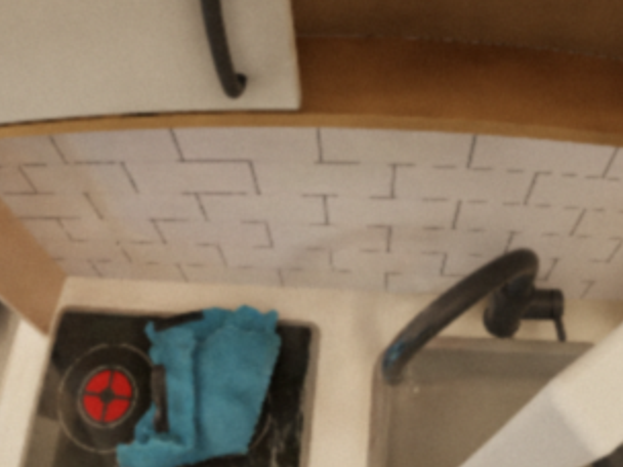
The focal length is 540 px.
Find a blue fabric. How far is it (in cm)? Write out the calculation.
Pixel: (216, 369)
Opposite edges: (152, 379), (262, 406)
Span in the image = sqrt((262 - 152)**2 + (406 - 379)**2) = 113 px
True span ~ 9.6 cm
Distance = focal length * true span / span in the image = 540 * 9.6 / 113 = 45.9 cm
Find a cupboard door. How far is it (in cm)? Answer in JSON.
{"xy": [574, 404], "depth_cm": 4.4}
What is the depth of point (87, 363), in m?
0.486
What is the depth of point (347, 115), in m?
0.239
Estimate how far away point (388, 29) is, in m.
0.264
